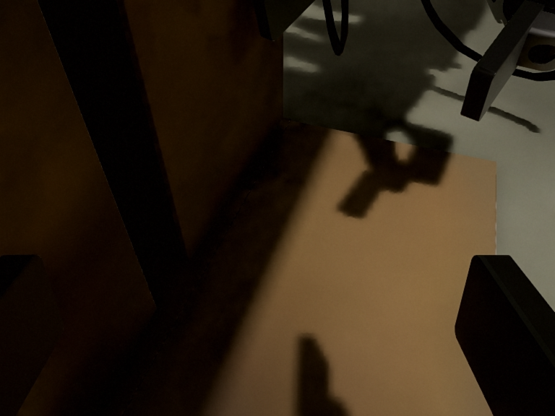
the spot at pixel (53, 284) depth value (cm): 12.7
camera-to-spot at pixel (466, 66) distance (cm): 35.9
the spot at pixel (63, 288) z-depth (cm): 13.1
the spot at pixel (183, 356) vs the spot at pixel (551, 342) farther: spot at pixel (183, 356)
the spot at pixel (430, 143) vs the spot at pixel (76, 185) farther: spot at pixel (430, 143)
the spot at pixel (551, 342) / the spot at pixel (63, 288) distance (cm): 12.2
